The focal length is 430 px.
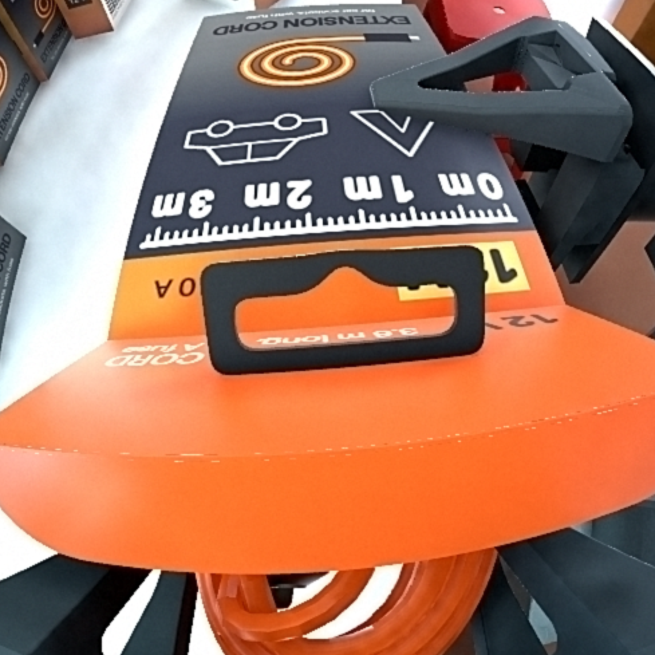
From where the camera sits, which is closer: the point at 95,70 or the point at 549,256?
the point at 549,256

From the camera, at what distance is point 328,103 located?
0.123 meters

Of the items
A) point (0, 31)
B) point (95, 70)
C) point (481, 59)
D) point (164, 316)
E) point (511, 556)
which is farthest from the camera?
point (95, 70)

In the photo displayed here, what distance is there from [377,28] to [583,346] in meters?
0.158

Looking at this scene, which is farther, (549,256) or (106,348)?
(549,256)

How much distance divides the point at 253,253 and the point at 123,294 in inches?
1.27

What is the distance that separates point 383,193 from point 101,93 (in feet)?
1.141

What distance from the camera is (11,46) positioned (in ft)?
0.849

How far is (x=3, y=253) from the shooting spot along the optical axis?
0.815 feet

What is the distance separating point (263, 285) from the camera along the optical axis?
0.199 feet

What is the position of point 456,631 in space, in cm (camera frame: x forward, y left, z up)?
(6.9, -2.5, -6.2)

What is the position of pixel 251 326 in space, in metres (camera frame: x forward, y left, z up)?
(0.089, 0.016, 0.000)

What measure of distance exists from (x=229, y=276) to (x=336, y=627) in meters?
0.239

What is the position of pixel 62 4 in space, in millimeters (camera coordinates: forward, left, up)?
(286, 272, 313)

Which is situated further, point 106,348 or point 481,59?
point 481,59

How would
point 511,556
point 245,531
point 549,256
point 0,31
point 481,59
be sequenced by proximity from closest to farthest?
point 245,531 < point 511,556 < point 481,59 < point 549,256 < point 0,31

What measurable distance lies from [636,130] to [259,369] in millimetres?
150

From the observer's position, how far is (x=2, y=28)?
23.8 cm

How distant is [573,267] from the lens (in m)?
0.174

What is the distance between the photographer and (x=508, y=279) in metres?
0.092

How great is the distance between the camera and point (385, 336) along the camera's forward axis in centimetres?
7.8

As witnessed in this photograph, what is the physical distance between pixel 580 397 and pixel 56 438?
63 millimetres

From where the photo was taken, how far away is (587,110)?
9.5 centimetres
